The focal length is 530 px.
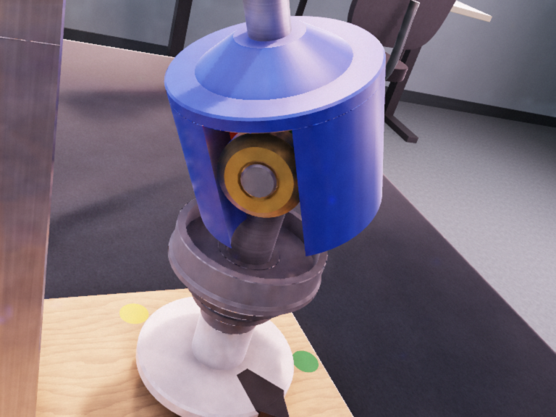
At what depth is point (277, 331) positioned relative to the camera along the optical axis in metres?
0.231

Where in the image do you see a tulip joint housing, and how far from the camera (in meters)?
(211, 76), 0.140 meters

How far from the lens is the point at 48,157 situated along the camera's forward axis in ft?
0.416

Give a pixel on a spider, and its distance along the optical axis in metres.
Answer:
(261,183), 0.141 metres

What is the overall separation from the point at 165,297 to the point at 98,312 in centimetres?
3.2

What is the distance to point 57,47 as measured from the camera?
4.47 inches

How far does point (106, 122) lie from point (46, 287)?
205mm

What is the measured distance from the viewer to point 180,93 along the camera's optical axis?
0.139m

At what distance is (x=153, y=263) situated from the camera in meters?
0.301

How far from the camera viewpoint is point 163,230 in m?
0.331

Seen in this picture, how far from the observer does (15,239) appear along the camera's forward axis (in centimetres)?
13.6

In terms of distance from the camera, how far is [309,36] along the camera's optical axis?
139mm

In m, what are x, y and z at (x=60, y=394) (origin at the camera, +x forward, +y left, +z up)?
(0.195, 0.081, -0.069)

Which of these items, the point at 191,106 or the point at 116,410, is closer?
the point at 191,106

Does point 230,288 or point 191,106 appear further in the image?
point 230,288

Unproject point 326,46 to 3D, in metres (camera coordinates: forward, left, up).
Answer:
(0.140, -0.013, 0.043)

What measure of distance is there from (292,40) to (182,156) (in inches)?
11.66

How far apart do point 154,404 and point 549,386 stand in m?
0.233

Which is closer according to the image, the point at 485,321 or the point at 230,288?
the point at 230,288
